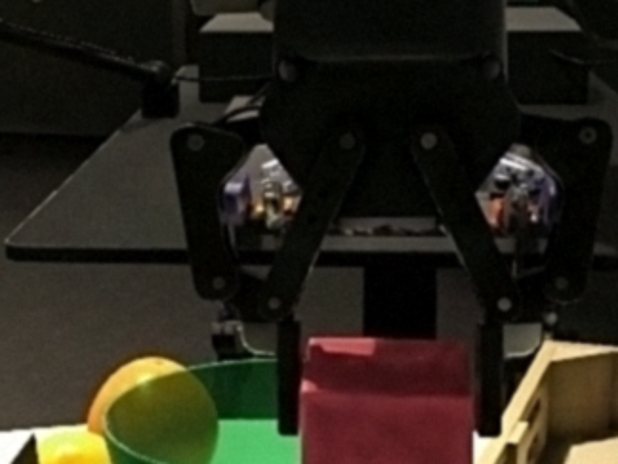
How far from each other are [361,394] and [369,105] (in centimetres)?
9.3

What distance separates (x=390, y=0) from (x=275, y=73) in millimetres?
50

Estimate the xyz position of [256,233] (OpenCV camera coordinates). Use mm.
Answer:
(-41, 2, 1118)

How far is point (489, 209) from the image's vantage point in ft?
3.784

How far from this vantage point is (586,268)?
461 millimetres

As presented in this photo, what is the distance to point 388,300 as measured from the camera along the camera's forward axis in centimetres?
116.7

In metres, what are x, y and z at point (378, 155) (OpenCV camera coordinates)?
(0.022, -0.024, 0.466)

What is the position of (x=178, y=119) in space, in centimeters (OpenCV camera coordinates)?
(-15.3, -13.1, 168.0)

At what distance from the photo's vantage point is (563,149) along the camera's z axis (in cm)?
46.1

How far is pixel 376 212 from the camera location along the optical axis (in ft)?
1.531

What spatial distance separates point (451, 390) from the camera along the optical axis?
456mm

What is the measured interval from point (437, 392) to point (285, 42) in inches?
4.75

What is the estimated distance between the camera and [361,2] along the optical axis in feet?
1.440

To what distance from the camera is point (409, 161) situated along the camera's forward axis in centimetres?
46.5

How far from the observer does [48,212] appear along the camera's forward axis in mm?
1191
